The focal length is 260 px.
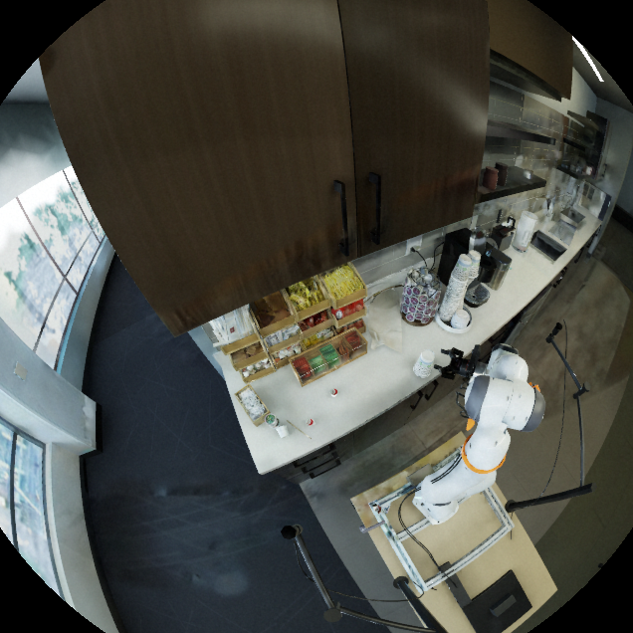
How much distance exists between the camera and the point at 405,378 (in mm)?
1144

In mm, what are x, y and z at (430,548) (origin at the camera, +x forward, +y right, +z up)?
(719, 480, -978)

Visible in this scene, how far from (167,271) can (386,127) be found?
25.29 inches

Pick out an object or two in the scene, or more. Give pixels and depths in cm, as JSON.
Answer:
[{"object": "wooden rack", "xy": [339, 311], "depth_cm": 118.8}, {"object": "white packets", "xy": [253, 404], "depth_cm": 108.7}, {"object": "wooden condiment organizer", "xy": [270, 318], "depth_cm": 109.5}, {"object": "door", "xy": [397, 110], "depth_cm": 50.3}, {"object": "wooden tea box", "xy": [307, 365], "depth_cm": 114.8}]

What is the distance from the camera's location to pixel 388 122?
1.707 feet

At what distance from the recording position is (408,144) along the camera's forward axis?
1.923 ft

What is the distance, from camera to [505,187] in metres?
1.014

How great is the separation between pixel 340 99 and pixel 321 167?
17.6 cm

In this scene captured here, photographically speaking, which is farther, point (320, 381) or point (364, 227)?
point (320, 381)

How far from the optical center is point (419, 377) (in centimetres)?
113.6

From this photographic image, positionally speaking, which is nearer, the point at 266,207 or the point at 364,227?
the point at 266,207

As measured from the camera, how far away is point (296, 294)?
1.093 meters

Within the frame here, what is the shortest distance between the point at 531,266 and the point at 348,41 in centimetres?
204.0

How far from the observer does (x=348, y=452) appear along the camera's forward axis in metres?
1.445

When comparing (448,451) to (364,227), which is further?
(448,451)

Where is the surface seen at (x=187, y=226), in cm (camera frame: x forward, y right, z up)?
(49.4, -27.7, 19.3)

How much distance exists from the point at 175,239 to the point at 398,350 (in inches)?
42.51

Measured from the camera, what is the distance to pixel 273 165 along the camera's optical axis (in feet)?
1.618
